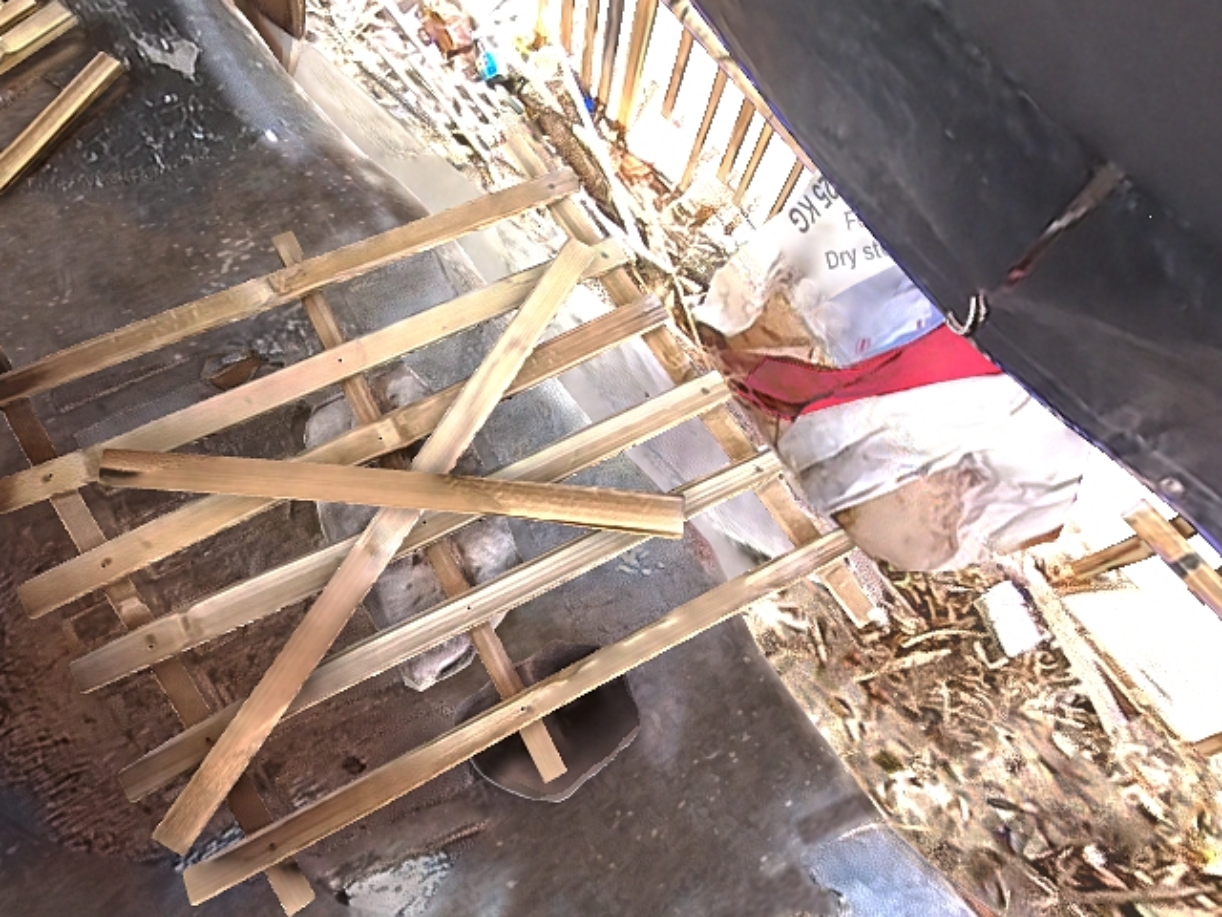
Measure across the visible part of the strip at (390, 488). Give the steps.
Physical size ≈ 41.1 cm
Opposite edges: (101, 461), (683, 517)
Size in pixels = √((683 - 101)² + (517 - 461)²) = 585 px
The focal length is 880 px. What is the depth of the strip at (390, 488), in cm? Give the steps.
Depth = focal length · physical size / size in pixels = 880 · 41.1 / 585 = 61.8 cm
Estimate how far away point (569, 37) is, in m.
1.805
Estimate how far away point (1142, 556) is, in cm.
121.9
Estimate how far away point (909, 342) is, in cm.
109.5
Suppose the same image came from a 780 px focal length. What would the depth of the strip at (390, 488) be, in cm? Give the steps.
Depth = focal length · physical size / size in pixels = 780 · 41.1 / 585 = 54.8 cm
